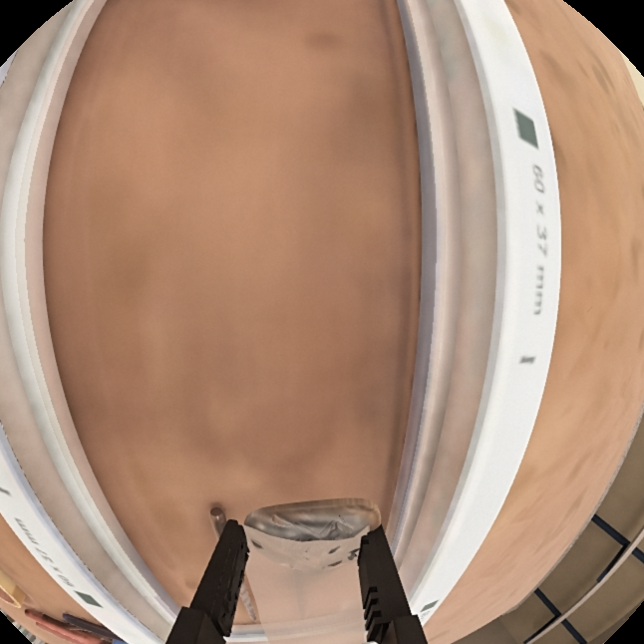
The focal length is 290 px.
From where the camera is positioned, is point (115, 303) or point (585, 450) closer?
point (115, 303)

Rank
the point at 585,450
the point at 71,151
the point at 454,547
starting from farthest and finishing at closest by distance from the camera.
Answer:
the point at 585,450 → the point at 454,547 → the point at 71,151

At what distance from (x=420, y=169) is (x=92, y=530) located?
224 millimetres

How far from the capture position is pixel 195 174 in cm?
8.5

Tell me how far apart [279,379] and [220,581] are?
0.07m

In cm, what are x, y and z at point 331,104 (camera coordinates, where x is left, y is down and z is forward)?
(-0.4, -8.5, 9.0)

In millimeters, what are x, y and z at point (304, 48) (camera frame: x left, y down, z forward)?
(7, -115, 82)

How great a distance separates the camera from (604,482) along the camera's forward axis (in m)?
0.29

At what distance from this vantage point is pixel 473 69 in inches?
2.64

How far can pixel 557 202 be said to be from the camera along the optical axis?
7.5cm

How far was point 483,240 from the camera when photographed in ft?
0.28

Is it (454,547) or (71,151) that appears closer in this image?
(71,151)

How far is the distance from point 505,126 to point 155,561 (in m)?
0.26

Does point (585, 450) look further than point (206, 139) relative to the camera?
Yes

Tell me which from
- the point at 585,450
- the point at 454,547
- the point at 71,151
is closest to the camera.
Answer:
the point at 71,151

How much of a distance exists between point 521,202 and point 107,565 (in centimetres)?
23.8

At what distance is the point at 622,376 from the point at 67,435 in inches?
18.77

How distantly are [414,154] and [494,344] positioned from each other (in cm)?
8.1

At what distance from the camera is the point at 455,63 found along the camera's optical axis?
0.244ft

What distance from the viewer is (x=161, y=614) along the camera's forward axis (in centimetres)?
10.1

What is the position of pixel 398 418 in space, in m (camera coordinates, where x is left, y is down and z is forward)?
(-0.035, 0.043, 0.122)

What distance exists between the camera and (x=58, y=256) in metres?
0.08

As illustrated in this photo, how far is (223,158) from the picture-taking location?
0.09 m
